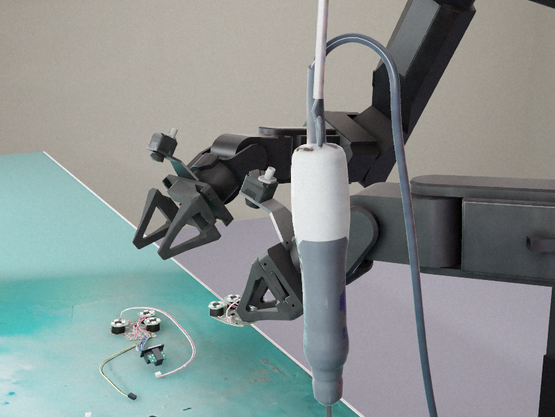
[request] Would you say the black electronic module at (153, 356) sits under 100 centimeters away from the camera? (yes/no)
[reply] yes
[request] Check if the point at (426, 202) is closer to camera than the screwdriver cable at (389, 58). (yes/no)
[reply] no
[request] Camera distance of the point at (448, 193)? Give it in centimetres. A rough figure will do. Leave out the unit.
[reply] 57
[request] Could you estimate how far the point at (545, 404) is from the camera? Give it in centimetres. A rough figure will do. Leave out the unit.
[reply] 107
